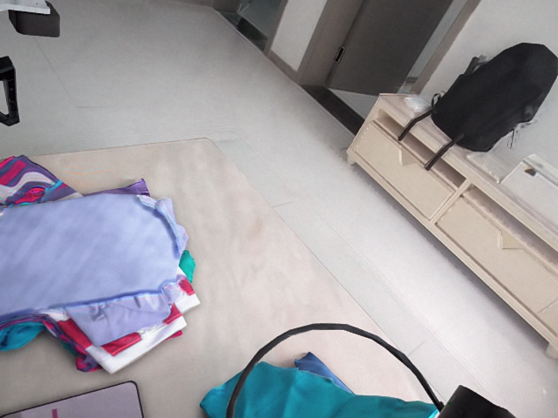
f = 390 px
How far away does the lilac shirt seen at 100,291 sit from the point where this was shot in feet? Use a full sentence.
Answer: The range from the camera to the lilac shirt seen at 100,291 is 2.0 feet.
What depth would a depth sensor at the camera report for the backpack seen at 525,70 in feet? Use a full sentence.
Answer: The backpack seen at 525,70 is at a depth of 5.4 feet.
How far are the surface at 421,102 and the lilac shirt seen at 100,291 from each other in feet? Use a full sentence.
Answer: In the real scene, the surface at 421,102 and the lilac shirt seen at 100,291 are separated by 6.3 feet, point to point.
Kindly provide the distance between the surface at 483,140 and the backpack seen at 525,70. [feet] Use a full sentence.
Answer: A string stretched from the surface at 483,140 to the backpack seen at 525,70 would measure 1.1 feet.
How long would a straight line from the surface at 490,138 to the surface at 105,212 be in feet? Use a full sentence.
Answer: The Euclidean distance from the surface at 490,138 to the surface at 105,212 measures 5.6 feet.
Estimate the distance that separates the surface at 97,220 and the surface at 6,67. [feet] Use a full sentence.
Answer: The distance of the surface at 97,220 from the surface at 6,67 is about 1.2 feet.
